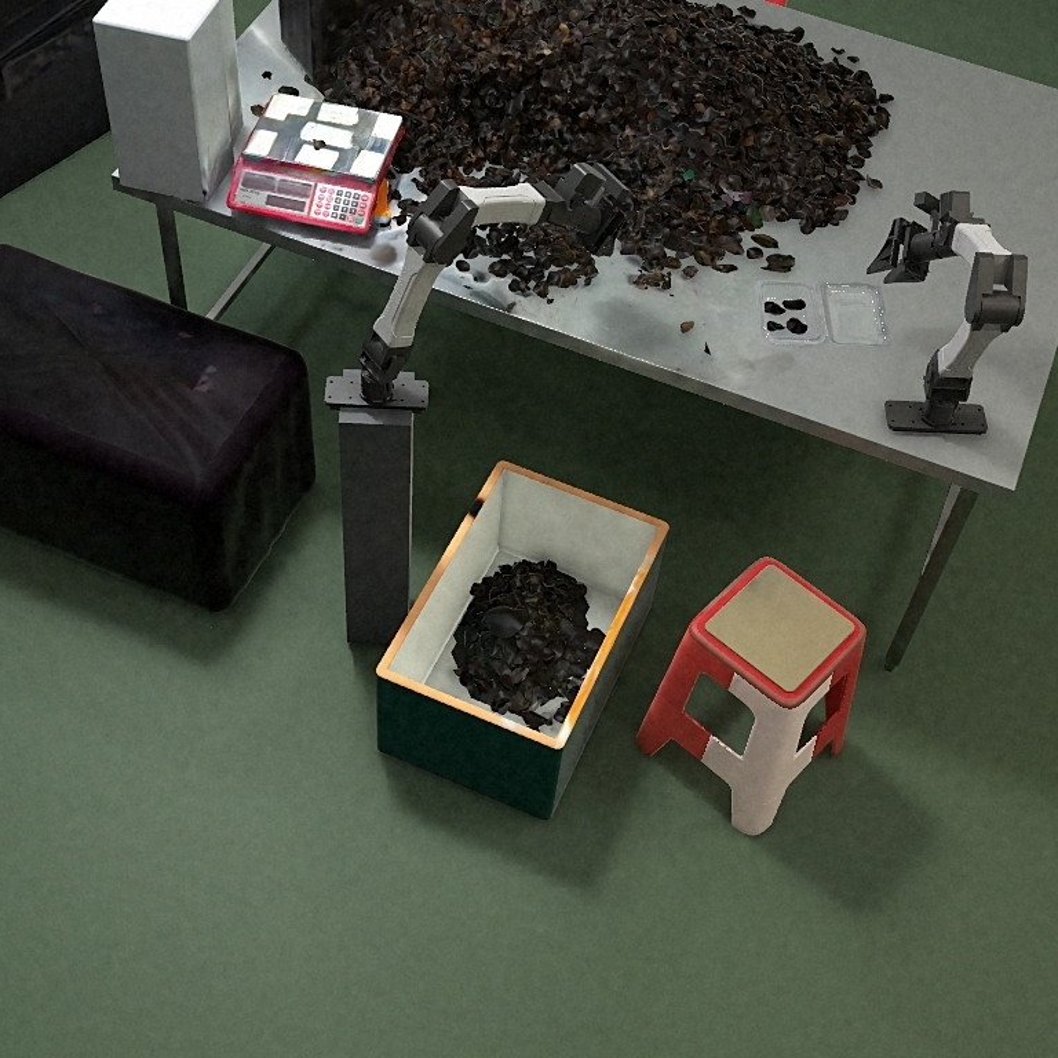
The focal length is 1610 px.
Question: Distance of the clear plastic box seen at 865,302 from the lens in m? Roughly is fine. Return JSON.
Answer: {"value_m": 3.4}

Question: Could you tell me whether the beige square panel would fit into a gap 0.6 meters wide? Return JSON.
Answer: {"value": true}

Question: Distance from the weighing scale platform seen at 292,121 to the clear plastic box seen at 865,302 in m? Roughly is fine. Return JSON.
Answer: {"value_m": 1.3}

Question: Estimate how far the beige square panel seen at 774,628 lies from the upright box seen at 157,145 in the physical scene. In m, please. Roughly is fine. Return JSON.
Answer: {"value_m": 1.6}

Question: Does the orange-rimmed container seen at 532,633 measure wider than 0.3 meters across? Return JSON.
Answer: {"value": true}

